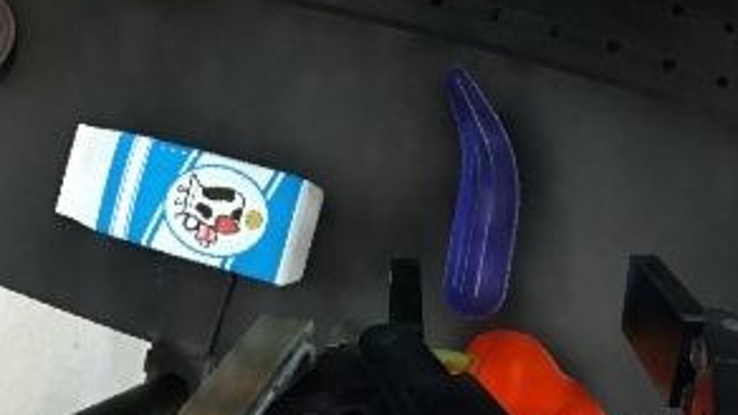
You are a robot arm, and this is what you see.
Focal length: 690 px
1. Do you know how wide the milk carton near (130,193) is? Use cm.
3.9 centimetres
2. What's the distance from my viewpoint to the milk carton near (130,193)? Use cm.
24.3 centimetres
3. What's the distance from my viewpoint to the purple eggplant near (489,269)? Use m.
0.250 metres
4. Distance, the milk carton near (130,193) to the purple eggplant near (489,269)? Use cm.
13.6 centimetres
